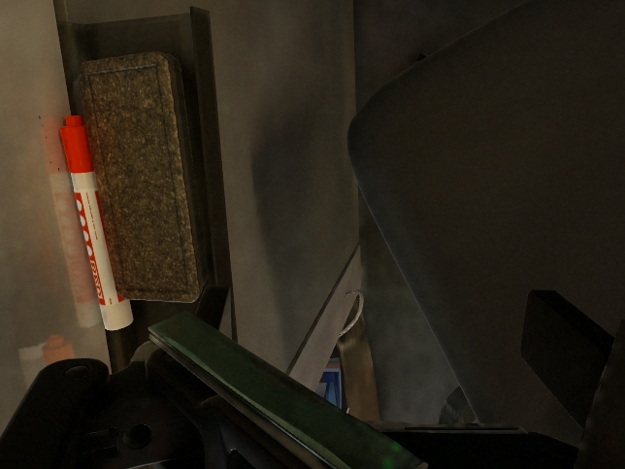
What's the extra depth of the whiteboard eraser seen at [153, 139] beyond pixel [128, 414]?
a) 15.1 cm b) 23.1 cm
a
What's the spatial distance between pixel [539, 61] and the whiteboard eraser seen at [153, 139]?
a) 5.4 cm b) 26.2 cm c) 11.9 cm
b
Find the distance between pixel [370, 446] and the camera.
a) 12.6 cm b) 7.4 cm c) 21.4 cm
b
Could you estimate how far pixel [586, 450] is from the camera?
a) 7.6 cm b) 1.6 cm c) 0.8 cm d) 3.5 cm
a
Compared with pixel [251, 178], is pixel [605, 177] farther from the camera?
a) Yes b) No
b
